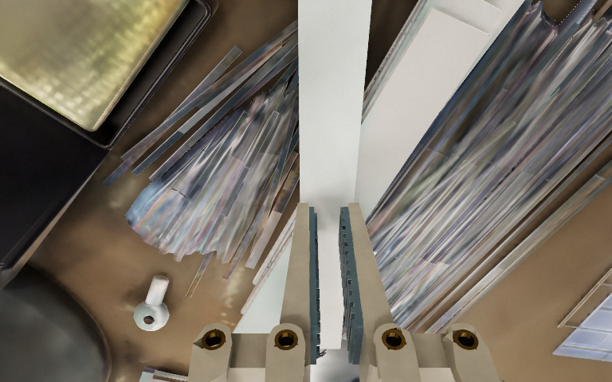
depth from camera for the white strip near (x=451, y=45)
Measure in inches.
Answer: 5.2 inches.
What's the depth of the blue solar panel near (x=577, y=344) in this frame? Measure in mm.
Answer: 247 millimeters.
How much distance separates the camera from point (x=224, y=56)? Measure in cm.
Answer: 14.5 centimeters.
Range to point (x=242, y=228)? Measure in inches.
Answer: 7.4 inches.
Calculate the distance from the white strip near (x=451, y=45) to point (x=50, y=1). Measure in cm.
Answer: 12.0 centimeters.
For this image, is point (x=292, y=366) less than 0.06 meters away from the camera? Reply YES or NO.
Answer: NO.
